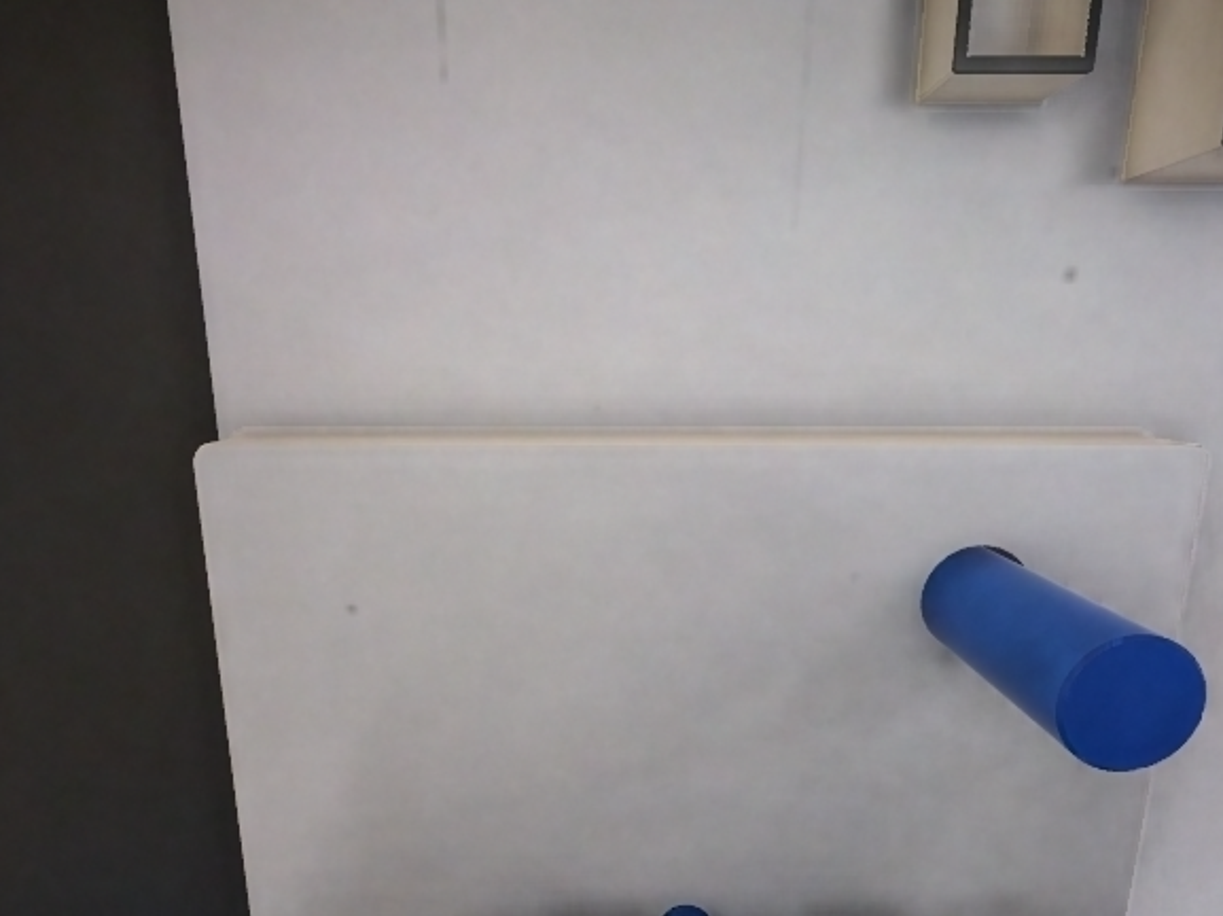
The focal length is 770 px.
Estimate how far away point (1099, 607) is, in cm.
9.1
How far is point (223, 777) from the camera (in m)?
0.148
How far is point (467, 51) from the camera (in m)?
0.113
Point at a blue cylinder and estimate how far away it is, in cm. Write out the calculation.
Location: (1033, 632)
Endpoints: (922, 598), (1193, 734)
Span in the image = √((1193 - 922)² + (734 - 598)²) = 303 px
True span ≈ 3.9 cm
Distance = focal length · true span / span in the image = 770 · 3.9 / 303 = 9.9 cm
